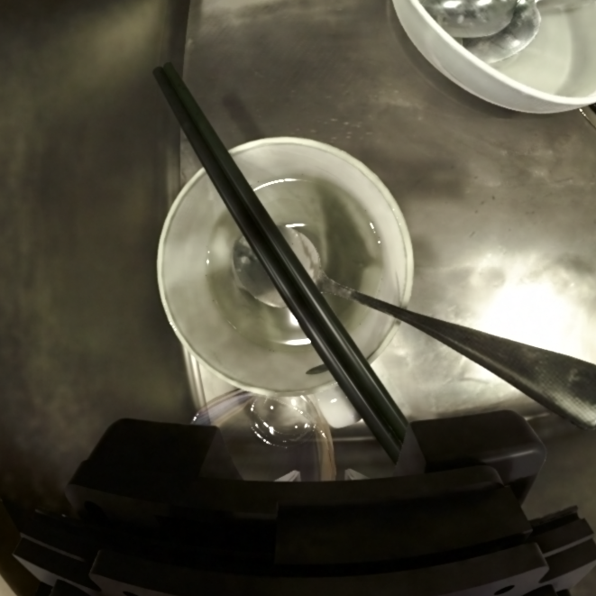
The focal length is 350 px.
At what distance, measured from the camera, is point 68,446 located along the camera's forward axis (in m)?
0.13

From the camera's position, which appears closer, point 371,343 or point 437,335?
point 437,335

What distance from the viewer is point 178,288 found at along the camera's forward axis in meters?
0.16

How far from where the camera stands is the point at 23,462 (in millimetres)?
102

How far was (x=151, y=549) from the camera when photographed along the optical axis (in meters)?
0.04

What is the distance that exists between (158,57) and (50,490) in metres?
0.27

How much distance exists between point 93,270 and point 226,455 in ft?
0.48

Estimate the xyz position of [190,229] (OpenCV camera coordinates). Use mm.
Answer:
(-53, -33, 163)

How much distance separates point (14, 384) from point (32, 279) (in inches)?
1.73

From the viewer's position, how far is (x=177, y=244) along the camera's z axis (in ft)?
0.51

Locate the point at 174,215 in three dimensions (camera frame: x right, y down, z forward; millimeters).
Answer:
(-54, -35, 143)

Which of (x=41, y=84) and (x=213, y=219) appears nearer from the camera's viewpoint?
(x=41, y=84)

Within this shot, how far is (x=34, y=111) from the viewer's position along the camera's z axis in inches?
4.35

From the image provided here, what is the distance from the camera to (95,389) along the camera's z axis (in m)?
0.15

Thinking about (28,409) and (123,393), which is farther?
(123,393)

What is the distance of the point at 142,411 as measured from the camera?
18.8 cm

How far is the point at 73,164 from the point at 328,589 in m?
0.19
